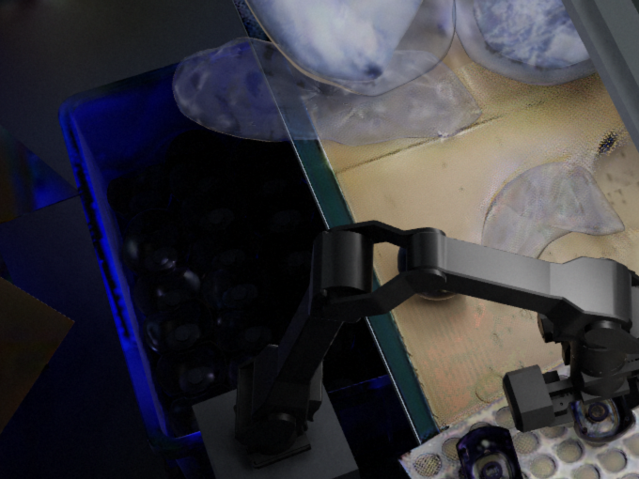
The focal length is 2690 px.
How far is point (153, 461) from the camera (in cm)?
368.7
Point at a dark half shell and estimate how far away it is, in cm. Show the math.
Location: (500, 471)
Opposite edges: (463, 472), (517, 457)
Size in the image = √((517 - 463)² + (472 - 457)²) = 56 px
True size ≈ 6.0 cm
Distance from the camera = focal length · true size / size in the image = 2690 · 6.0 / 56 = 288.2 cm
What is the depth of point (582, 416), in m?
2.80
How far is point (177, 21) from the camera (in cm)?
401.4
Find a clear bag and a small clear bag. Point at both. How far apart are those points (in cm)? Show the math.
Clear bag: at (243, 104), depth ≈ 303.8 cm
Small clear bag: at (541, 193), depth ≈ 292.0 cm
Difference in the image plane ≈ 34.4 cm
Depth difference = 303.8 - 292.0 = 11.8 cm
Distance = √(difference in the image plane² + depth difference²) = √(34.4² + 11.8²) = 36.4 cm
